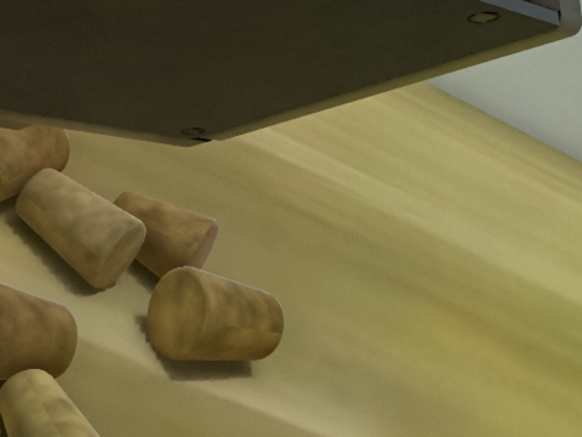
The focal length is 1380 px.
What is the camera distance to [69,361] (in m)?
0.31

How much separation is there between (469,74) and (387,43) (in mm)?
450

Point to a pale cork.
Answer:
(64, 226)

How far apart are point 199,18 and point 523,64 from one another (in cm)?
48.0

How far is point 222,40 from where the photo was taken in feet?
0.62

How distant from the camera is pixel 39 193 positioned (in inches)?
14.03

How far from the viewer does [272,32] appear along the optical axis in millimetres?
187

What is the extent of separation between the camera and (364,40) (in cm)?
19.4

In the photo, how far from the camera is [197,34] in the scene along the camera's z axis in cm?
18.6

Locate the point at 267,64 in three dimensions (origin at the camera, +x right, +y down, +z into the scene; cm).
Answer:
(-0.3, -2.2, 20.2)

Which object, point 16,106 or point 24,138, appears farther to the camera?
point 24,138

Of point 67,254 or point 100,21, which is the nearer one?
point 100,21

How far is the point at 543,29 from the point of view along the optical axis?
0.20 meters

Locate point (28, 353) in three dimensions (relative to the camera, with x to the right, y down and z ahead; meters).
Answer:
(-0.057, 0.029, 0.301)

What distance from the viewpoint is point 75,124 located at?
0.23 metres

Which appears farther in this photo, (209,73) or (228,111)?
(228,111)

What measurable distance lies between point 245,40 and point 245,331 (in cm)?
17.1

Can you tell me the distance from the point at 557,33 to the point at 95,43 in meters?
0.07
